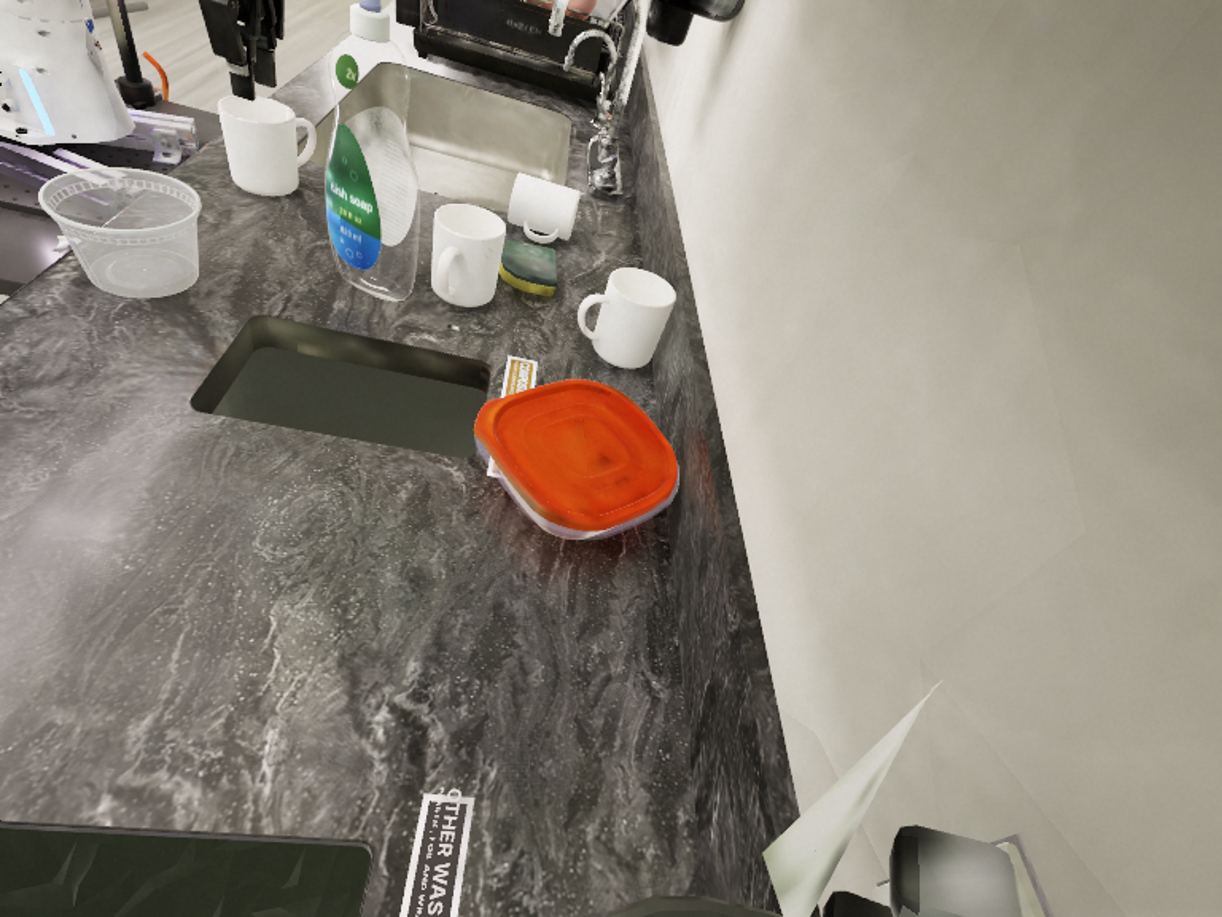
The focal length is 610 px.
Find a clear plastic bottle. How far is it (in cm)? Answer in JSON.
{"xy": [376, 117], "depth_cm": 55.0}
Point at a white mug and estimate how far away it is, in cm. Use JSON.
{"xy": [253, 153], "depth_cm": 71.4}
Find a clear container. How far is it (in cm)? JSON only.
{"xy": [134, 250], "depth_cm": 54.0}
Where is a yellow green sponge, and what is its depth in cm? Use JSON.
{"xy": [535, 265], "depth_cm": 78.0}
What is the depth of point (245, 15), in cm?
60.7
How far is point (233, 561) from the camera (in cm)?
42.8
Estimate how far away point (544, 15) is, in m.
1.22
